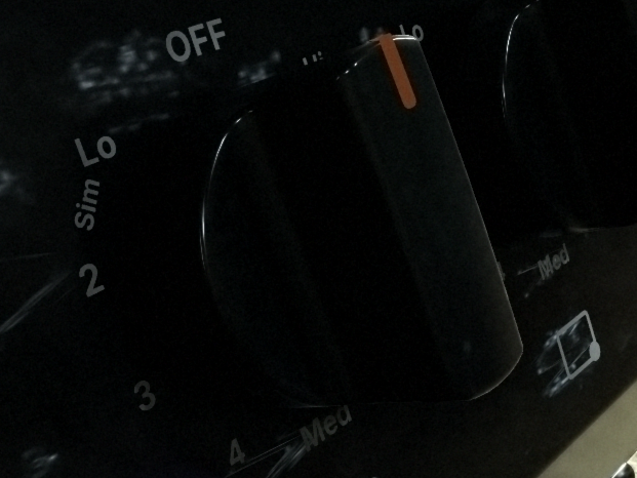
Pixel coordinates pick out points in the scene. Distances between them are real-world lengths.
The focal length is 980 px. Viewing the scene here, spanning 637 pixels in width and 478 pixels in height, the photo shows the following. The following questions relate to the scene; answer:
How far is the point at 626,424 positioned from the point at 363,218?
0.14 meters

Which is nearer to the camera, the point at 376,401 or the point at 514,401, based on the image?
the point at 376,401

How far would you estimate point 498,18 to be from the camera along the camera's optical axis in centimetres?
18.2

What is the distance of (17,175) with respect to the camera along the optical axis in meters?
0.13

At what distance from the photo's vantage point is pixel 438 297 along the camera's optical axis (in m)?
0.13

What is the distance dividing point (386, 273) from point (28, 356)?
0.156ft

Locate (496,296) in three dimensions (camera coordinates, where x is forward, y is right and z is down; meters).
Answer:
(0.134, 0.024, 0.008)

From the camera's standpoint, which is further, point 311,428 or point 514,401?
point 514,401

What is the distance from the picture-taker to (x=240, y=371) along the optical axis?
132 millimetres

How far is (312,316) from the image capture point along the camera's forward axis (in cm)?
13.6

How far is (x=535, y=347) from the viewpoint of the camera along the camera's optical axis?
0.20m

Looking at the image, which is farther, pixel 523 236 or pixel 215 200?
pixel 523 236

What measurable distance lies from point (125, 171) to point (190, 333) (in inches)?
0.98

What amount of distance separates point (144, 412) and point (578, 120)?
98 mm

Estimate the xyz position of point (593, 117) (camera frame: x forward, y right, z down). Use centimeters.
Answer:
(18.2, 5.0, -2.2)

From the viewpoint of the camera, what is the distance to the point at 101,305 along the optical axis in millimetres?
133

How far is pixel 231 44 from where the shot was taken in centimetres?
15.3
